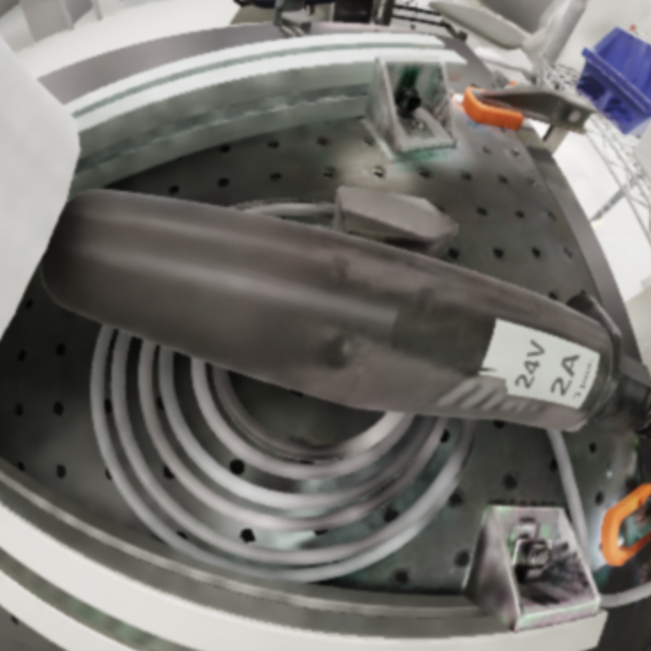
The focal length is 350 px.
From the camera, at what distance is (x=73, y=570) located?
6.2 centimetres

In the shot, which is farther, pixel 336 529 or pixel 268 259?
pixel 336 529

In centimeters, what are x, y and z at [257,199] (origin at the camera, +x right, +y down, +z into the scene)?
(-3.2, -5.8, 15.3)

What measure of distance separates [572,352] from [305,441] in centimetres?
9.0

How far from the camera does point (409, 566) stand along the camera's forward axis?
0.339ft

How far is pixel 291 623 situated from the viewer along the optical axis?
0.067 m

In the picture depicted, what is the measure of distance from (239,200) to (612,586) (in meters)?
0.278

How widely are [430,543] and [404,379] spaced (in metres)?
0.075

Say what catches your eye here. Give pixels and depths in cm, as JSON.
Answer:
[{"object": "grey cable", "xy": [621, 597], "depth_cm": 7.1}]

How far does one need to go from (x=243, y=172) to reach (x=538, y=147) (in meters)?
0.215

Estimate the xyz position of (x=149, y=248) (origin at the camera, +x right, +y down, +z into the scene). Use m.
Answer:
(-0.046, -0.020, 0.082)

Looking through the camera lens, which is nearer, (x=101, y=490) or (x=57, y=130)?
(x=57, y=130)

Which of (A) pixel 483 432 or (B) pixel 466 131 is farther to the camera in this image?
(B) pixel 466 131

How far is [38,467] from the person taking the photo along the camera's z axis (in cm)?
10.3

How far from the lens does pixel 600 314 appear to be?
93mm

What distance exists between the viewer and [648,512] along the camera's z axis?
96mm

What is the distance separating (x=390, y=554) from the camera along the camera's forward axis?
0.344ft

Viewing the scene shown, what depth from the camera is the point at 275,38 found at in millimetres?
237
